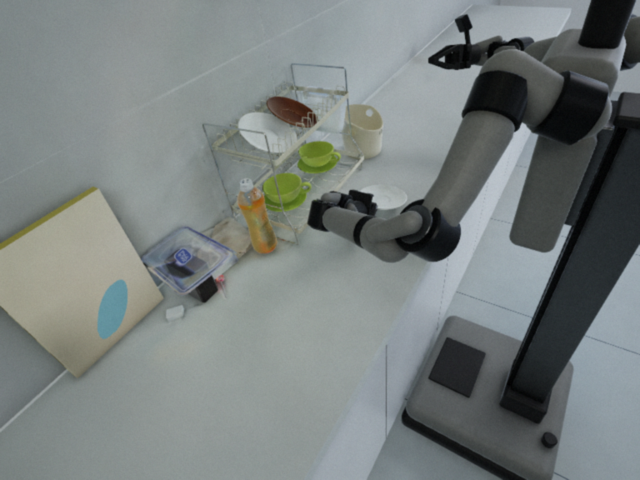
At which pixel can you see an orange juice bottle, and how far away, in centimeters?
(254,197), 92.2 centimeters

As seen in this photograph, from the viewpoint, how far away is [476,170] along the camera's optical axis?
57.1 cm

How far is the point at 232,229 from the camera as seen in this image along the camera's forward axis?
1.084 m

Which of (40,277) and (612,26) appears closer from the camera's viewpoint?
(612,26)

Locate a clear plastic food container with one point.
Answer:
[206, 257]

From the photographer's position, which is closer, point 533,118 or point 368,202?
point 533,118

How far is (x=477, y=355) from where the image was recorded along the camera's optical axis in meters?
1.458

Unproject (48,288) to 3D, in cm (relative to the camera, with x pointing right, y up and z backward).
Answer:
(-49.8, -9.0, -71.3)

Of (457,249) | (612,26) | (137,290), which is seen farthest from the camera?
(457,249)

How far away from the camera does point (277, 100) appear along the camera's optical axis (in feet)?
3.652

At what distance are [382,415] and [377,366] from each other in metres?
0.333

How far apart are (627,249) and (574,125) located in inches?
15.02

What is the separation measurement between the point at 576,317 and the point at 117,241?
1077 millimetres

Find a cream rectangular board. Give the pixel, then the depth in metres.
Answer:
(87,282), 0.774 metres

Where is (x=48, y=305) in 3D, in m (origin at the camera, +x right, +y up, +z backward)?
(-0.505, -0.122, -0.722)

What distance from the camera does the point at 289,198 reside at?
1063 millimetres

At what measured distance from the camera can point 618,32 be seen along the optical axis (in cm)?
61.0

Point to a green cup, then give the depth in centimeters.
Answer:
(311, 152), 125.4 centimeters

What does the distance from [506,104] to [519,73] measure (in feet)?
0.167

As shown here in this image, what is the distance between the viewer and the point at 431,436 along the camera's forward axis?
137.2 cm

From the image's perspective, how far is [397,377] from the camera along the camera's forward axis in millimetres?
1208
